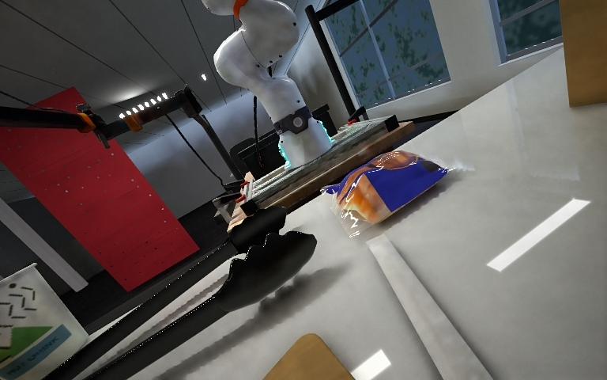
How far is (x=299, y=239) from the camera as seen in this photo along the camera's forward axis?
0.160 metres

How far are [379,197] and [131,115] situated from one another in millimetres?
630

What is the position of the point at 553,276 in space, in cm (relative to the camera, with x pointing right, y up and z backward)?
(10.7, -3.7, -9.2)

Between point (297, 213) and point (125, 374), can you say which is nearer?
point (125, 374)

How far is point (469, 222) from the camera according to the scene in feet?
0.455

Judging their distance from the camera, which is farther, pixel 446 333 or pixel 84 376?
pixel 84 376

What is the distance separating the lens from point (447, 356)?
0.079 metres

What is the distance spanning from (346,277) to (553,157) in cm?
17.2

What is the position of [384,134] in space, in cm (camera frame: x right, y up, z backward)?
(23.8, 16.4, -62.6)

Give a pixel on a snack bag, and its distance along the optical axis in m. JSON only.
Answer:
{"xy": [367, 207], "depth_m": 0.187}

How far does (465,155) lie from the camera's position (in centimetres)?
21.6

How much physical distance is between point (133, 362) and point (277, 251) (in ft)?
0.408

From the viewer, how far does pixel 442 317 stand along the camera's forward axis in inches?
3.65

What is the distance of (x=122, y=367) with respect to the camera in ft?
0.482

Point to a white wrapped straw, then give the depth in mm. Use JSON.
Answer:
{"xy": [468, 364], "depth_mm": 75}

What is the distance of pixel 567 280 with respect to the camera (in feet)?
0.289

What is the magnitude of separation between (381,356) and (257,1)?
662mm

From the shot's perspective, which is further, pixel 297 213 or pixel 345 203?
pixel 297 213

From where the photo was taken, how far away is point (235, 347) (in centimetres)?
14.1
